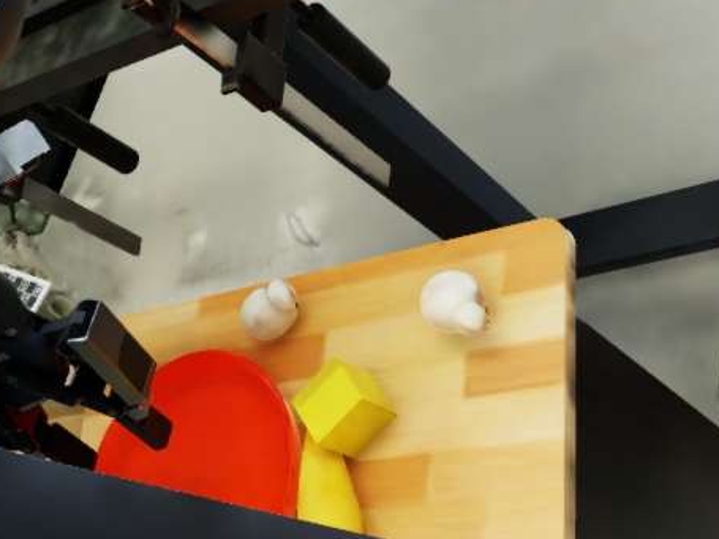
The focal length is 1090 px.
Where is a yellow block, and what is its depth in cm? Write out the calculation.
Position in the image: (334, 394)
Edge pixels: (313, 378), (373, 439)
Size in pixels = √((373 − 313)² + (439 − 378)²) = 86 px
True size ≈ 5.1 cm
Distance from the camera = focal length × true size ÷ size in pixels = 1090 × 5.1 ÷ 86 = 64.6 cm
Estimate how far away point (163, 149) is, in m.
1.75
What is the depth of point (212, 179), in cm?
166.5
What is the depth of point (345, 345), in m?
0.69
